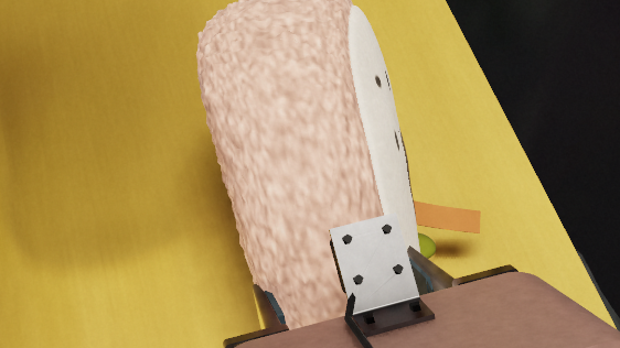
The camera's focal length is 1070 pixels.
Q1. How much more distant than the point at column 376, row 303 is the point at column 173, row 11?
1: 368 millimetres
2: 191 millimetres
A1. 1

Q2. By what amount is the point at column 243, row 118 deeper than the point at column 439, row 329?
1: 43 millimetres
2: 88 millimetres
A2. 2

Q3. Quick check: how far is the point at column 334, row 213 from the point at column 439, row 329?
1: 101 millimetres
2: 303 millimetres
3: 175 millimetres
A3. 1

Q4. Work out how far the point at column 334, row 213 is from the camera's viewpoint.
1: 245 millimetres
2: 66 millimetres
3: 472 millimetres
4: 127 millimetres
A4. 3

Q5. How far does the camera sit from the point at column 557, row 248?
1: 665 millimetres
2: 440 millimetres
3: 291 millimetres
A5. 1

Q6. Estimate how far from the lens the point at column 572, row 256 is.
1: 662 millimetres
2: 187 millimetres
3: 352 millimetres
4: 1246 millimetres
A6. 1

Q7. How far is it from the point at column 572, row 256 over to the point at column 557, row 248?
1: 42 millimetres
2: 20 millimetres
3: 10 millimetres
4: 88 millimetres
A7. 3

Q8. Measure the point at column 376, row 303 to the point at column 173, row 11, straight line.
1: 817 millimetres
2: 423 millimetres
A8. 2

